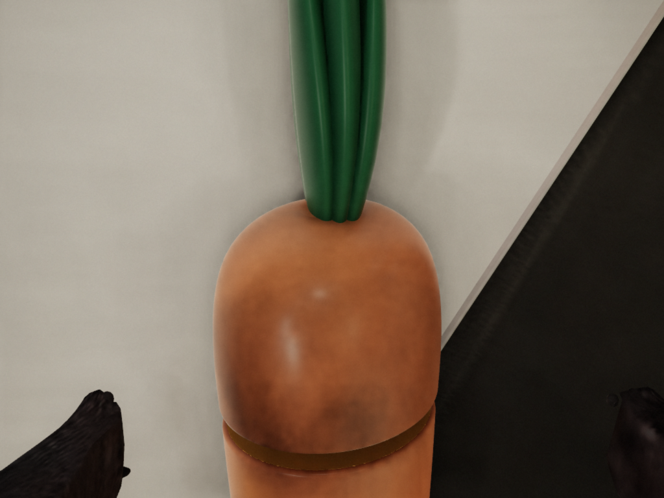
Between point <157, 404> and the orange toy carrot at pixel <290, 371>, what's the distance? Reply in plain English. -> Estimated: 57mm.
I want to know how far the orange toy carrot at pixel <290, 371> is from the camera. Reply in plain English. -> Depth: 117mm.
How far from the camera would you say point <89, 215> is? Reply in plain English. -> Roughly 146mm.
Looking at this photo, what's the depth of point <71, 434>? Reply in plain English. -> Looks like 97mm.
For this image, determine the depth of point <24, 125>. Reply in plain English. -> Close to 139mm.
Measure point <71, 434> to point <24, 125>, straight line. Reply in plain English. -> About 66mm.
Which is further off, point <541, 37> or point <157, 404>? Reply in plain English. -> Point <157, 404> is farther.
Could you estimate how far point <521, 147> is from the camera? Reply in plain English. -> Its depth is about 143mm.
